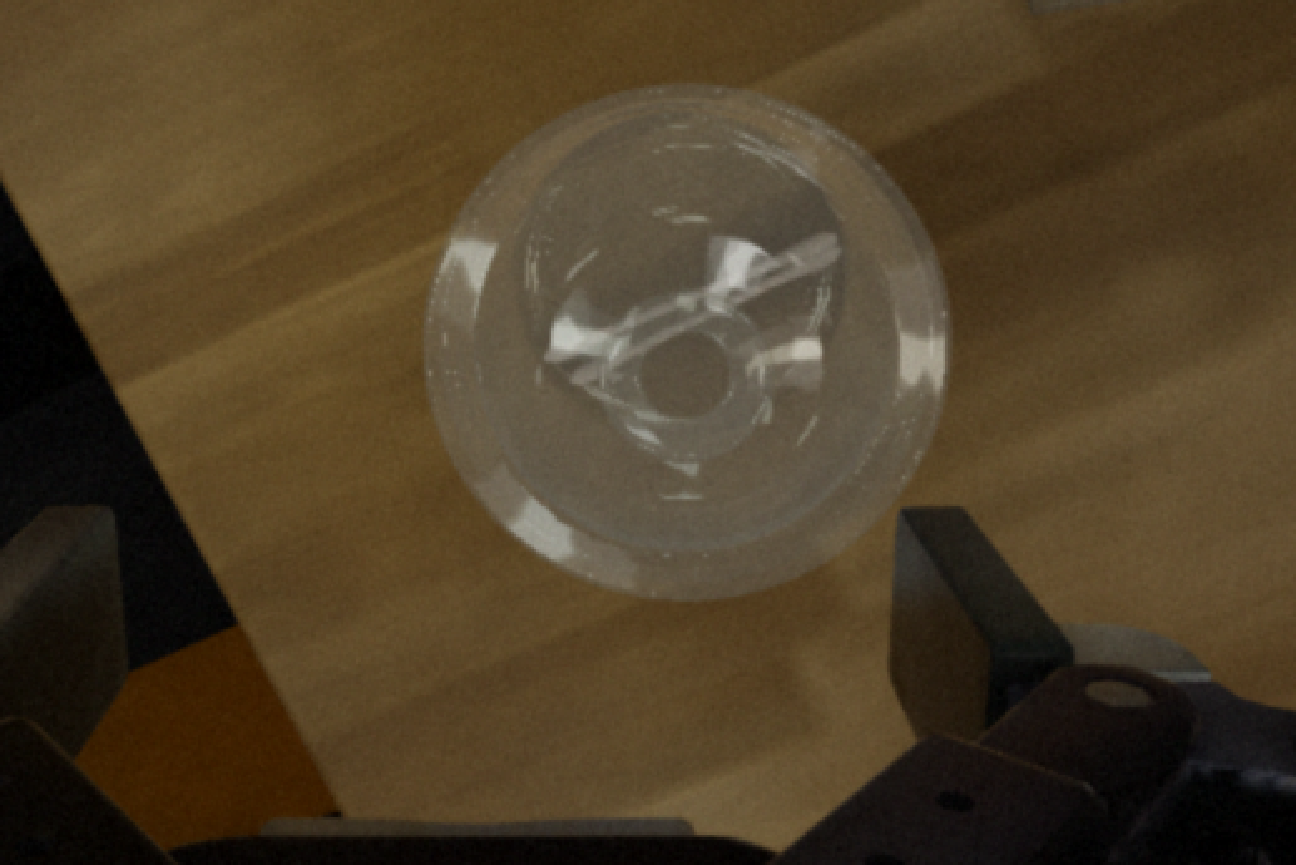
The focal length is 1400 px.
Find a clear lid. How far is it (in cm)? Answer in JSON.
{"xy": [760, 392], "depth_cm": 22.6}
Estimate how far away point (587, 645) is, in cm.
36.8
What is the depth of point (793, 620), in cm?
36.2
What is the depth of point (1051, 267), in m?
0.339
